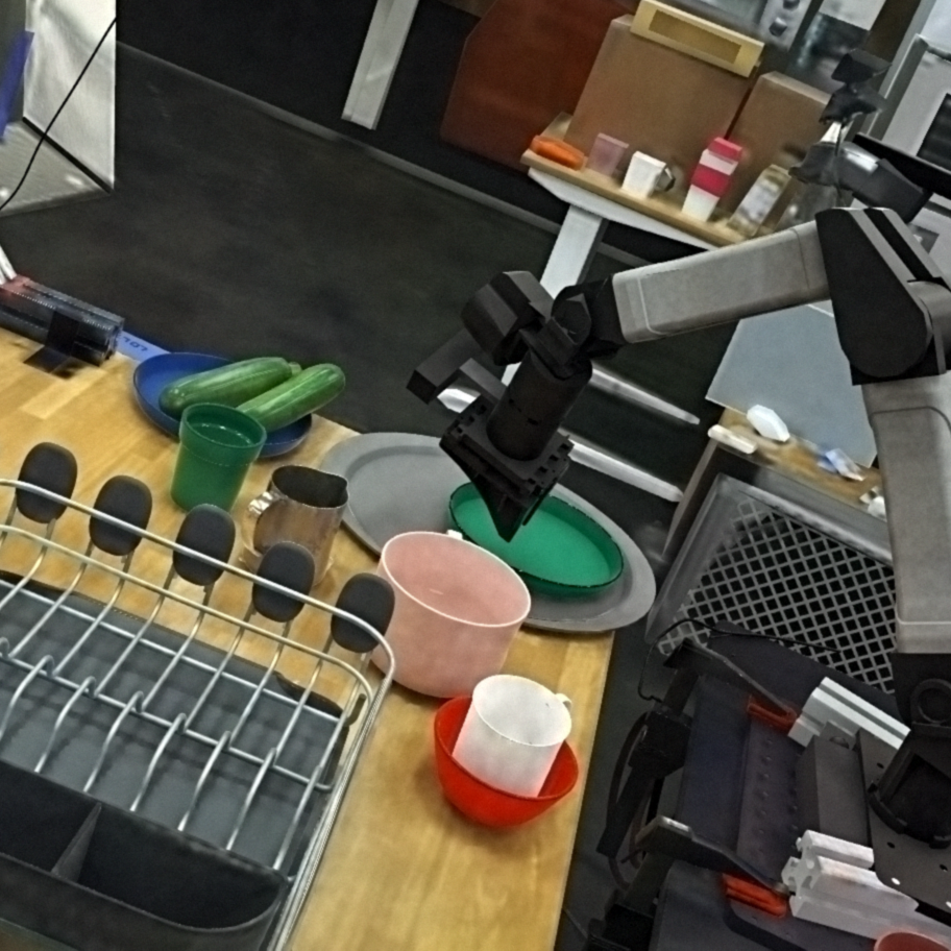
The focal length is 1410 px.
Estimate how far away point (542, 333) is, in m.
1.141
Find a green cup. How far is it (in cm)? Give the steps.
Pixel: (214, 481)
Edges: (177, 453), (251, 465)
Apparent size = sqrt((251 - 177)^2 + (465 - 453)^2) = 75 px
Real size: about 6.5 cm
Depth = focal length * real size / apparent size = 1410 * 6.5 / 75 = 122.2 cm
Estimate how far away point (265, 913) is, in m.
0.649
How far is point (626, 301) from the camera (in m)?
1.098
